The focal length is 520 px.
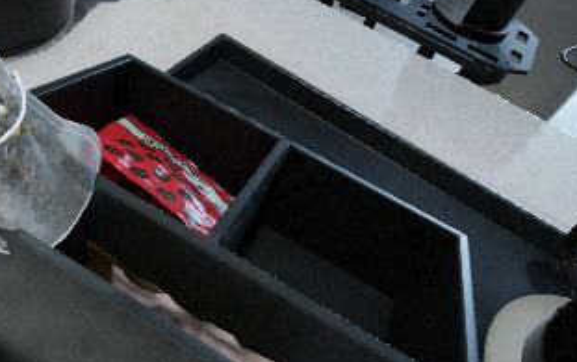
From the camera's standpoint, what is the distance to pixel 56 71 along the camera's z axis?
0.934 ft

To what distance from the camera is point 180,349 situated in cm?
11.3

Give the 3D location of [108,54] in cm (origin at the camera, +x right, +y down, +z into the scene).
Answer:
(-11.2, -7.9, 30.9)

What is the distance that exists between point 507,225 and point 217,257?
0.224 m

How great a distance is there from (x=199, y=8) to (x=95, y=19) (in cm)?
8.2

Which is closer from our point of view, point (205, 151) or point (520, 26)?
point (205, 151)

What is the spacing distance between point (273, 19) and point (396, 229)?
0.237m

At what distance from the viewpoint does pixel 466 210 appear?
0.318 meters

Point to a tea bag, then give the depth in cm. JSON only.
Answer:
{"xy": [47, 193], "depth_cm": 12.4}

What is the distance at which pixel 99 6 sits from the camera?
338 mm

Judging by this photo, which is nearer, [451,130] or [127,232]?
[127,232]

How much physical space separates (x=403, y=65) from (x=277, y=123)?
0.153 meters

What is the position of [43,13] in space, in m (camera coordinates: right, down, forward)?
(-0.139, -0.095, 0.276)

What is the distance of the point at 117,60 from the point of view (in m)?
0.211

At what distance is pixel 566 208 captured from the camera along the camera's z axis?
361 mm

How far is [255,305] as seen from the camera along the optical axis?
152mm

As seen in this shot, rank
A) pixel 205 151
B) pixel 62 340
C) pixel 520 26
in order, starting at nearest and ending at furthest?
pixel 62 340
pixel 205 151
pixel 520 26

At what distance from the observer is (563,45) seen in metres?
1.543
